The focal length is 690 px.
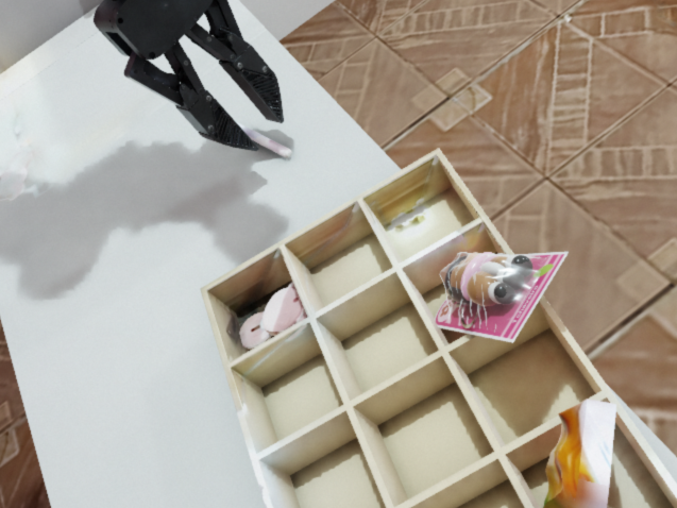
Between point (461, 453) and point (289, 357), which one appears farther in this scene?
point (289, 357)

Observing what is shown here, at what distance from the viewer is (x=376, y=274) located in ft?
1.81

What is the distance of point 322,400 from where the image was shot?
516mm

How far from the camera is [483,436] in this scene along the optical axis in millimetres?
465

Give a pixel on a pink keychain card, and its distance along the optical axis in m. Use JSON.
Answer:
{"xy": [501, 285], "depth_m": 0.410}

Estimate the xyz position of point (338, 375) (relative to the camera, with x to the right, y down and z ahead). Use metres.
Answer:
(0.000, 0.081, 0.470)

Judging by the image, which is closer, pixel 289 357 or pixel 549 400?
pixel 549 400

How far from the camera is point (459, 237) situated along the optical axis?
491 millimetres

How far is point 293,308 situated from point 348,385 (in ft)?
0.29

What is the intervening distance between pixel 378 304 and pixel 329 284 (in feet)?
0.20

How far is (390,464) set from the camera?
0.47m

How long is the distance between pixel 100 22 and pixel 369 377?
34.0 centimetres

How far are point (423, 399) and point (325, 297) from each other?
0.12 meters

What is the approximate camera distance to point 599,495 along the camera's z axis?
34.6 cm

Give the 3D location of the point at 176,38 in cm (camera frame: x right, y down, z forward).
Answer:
(-12.6, -16.8, 52.7)

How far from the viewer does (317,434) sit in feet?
1.53

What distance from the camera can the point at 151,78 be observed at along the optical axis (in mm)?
544

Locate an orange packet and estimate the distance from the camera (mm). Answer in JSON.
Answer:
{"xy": [588, 498], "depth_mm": 350}

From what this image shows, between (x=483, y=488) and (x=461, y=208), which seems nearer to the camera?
(x=483, y=488)
